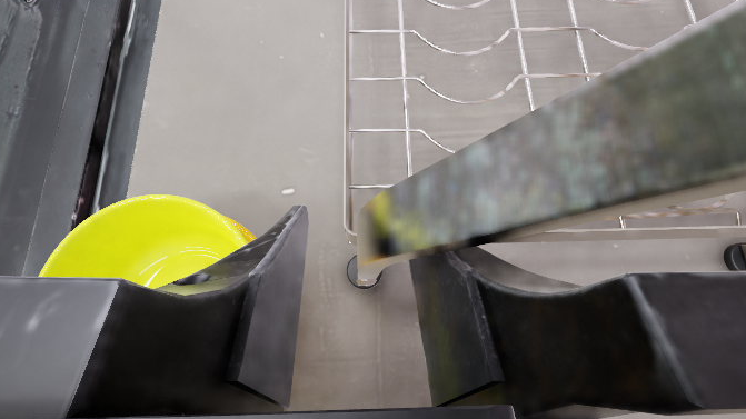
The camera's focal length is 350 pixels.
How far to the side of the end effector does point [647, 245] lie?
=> Approximately 20.5cm right.
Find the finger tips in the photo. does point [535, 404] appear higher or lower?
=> In the photo, point [535, 404] appears lower than the finger tips.
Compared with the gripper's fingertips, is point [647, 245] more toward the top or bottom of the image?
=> Point [647, 245] is closer to the bottom edge than the gripper's fingertips.
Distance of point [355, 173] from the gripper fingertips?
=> The gap is 12.3cm.
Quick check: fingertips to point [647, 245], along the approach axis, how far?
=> Roughly 2.5cm ahead of the tips.
